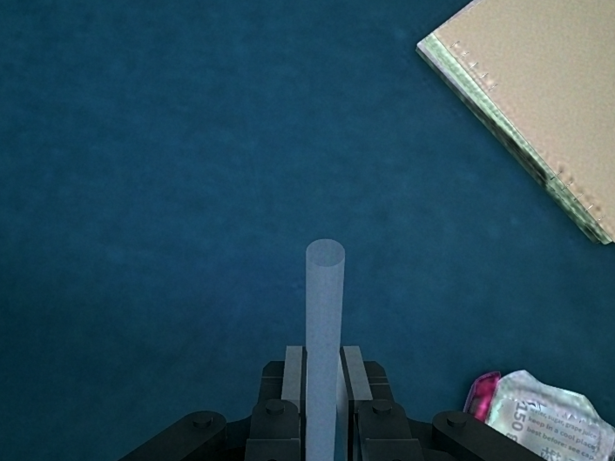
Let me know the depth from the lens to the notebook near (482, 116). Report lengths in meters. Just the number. 0.53
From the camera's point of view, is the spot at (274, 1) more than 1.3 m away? No
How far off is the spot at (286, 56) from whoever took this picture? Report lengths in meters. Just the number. 0.54
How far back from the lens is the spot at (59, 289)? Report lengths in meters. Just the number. 0.48
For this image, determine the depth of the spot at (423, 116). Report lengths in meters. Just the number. 0.54
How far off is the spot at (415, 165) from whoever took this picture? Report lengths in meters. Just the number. 0.53
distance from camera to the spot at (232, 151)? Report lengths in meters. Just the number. 0.52
